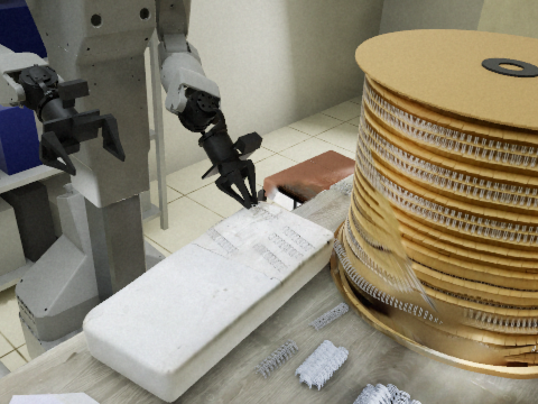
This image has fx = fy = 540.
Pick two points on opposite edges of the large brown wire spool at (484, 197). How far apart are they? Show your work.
True size ≈ 60.6 cm
Endpoints: (463, 369), (505, 33)
Size in the image = √((505 - 463)² + (369 - 33)²) = 339 px
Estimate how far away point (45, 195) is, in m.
2.19
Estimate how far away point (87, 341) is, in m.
0.80
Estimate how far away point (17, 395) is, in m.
0.76
